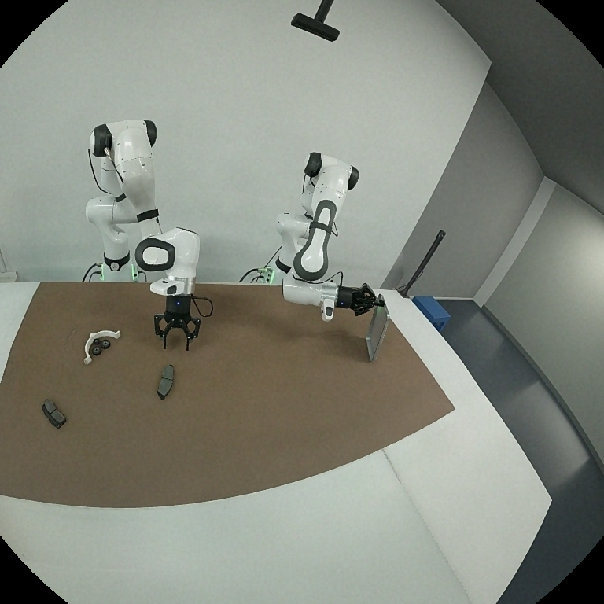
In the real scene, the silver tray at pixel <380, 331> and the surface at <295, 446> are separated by 51.1 cm, point to point.
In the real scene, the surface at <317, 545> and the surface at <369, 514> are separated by 16.6 cm, point to point.
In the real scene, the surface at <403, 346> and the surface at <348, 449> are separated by 62.2 cm, point to point.
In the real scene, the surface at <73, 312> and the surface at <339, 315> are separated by 107.5 cm, point to point.
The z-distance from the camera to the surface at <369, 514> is 51.3 cm.
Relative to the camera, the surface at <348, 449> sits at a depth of 66.2 cm.
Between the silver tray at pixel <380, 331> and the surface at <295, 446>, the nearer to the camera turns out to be the surface at <295, 446>.
